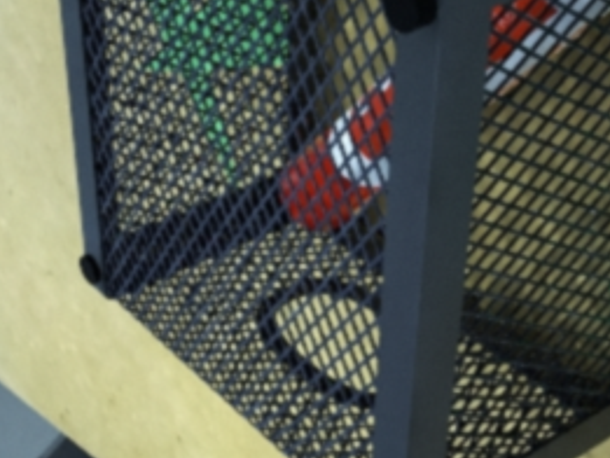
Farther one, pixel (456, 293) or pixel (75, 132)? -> Pixel (75, 132) sits farther back.
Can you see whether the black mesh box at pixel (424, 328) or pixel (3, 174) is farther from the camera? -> pixel (3, 174)
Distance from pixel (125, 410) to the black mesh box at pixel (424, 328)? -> My estimate is 28.3 centimeters.
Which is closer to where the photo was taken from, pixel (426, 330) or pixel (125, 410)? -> That's pixel (426, 330).
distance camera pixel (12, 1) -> Close to 42.4 centimeters.
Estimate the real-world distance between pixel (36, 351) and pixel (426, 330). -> Around 34.1 centimeters.
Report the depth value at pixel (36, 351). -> It's roughly 52.1 centimeters from the lens.
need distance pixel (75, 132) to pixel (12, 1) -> That's roughly 16.6 centimeters.
